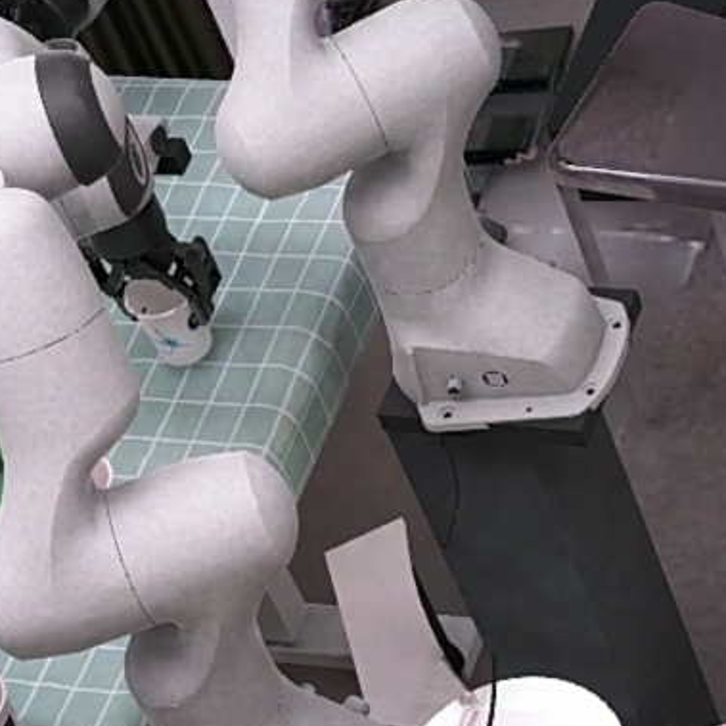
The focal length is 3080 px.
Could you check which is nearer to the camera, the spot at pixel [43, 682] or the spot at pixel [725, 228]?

the spot at pixel [43, 682]

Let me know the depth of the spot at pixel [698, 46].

approx. 3.41m

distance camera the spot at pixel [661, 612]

approx. 3.14m

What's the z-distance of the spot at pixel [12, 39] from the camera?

approx. 2.36m

